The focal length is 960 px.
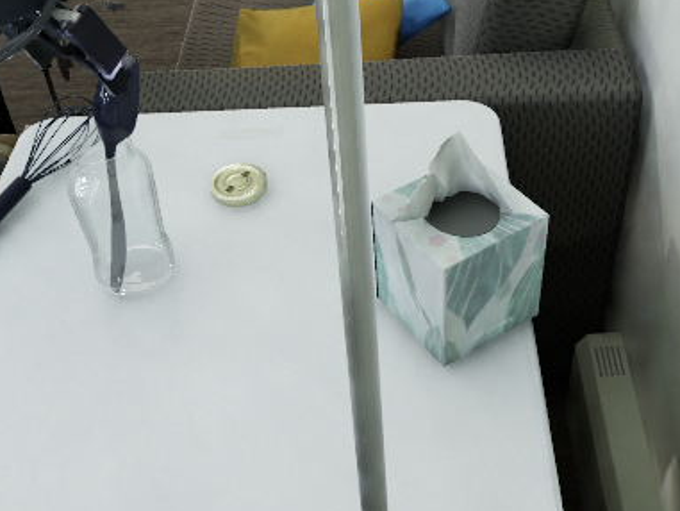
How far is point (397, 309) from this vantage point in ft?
3.05

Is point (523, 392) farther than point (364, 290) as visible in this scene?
Yes

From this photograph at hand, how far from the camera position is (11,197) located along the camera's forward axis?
107.0cm

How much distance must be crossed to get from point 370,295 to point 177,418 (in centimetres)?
52.0

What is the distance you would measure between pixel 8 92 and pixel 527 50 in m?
1.61

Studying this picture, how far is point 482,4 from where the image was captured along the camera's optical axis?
4.388ft

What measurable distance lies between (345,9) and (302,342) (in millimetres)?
644

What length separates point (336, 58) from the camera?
0.32 m

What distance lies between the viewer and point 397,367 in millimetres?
898

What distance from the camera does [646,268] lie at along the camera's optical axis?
1.33 m

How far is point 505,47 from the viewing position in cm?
135.3

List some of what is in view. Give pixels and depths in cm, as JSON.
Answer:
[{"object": "clear glass bottle", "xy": [120, 184], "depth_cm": 88.6}, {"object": "tissue", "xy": [459, 167], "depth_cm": 83.3}]

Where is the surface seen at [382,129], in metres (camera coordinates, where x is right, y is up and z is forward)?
(0.051, 0.152, 1.153)

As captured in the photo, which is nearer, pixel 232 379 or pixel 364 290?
pixel 364 290

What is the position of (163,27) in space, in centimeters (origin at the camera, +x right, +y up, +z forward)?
(-49.8, 64.1, 266.0)

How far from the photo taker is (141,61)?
8.344 ft

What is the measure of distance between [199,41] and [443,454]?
112.7cm
